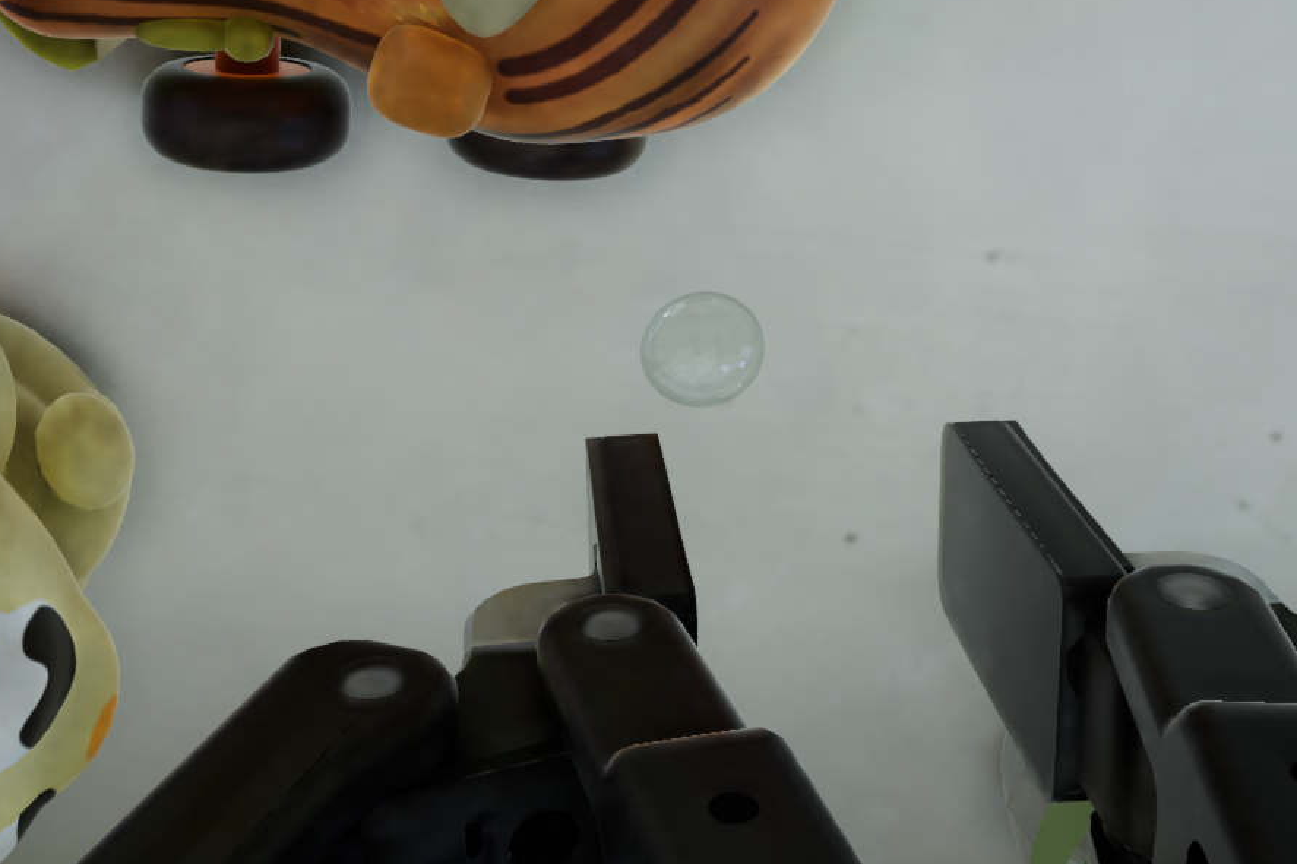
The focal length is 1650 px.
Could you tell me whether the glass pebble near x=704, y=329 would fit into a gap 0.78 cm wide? No.
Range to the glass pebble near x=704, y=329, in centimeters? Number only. 25.4
